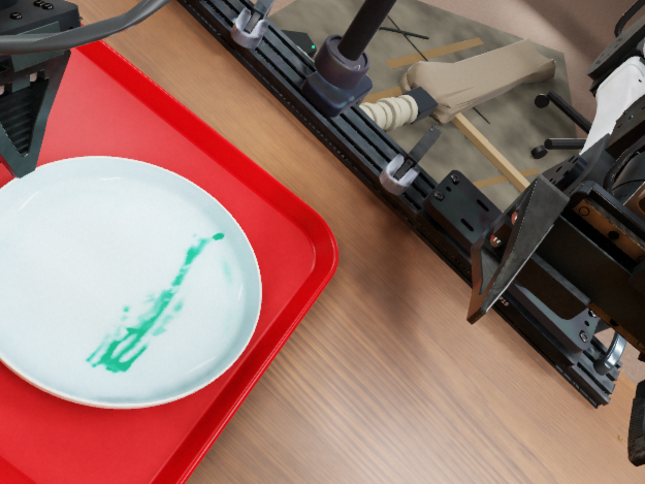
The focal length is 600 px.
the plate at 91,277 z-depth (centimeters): 39.5
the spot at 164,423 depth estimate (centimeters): 36.8
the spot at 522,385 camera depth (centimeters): 52.8
